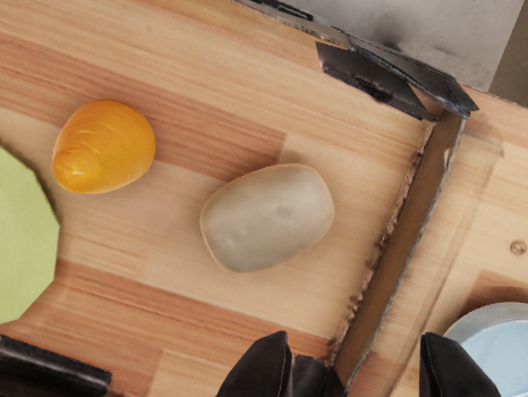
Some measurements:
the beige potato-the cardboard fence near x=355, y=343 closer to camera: The beige potato.
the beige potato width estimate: 5 cm.
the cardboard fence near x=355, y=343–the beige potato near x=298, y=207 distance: 8 cm.
